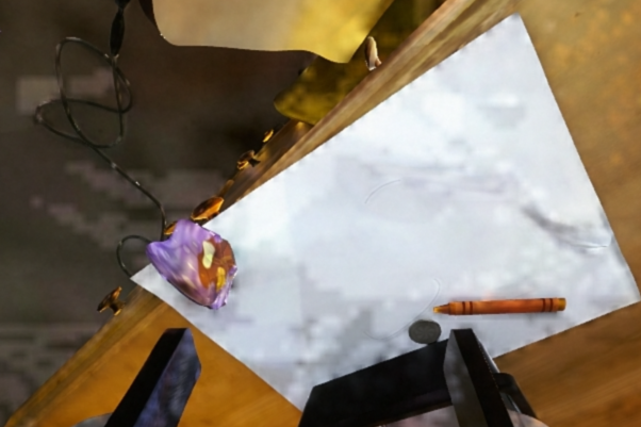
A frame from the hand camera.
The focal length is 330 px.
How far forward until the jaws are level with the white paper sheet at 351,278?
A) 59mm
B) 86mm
B
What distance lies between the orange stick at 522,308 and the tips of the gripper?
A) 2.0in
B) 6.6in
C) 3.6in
B
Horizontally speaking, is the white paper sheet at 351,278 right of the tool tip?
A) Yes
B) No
A
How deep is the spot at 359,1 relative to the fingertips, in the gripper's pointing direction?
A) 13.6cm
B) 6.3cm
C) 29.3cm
C
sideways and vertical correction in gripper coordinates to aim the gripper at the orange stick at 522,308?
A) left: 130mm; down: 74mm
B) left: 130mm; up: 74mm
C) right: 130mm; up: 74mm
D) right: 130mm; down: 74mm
D
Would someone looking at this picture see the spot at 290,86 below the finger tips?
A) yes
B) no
B
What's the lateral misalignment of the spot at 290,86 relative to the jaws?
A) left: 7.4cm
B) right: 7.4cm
A
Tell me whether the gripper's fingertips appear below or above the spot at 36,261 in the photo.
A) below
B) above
A
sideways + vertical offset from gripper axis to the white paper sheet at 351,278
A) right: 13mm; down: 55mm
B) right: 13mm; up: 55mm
A
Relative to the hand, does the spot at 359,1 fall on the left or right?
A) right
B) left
A
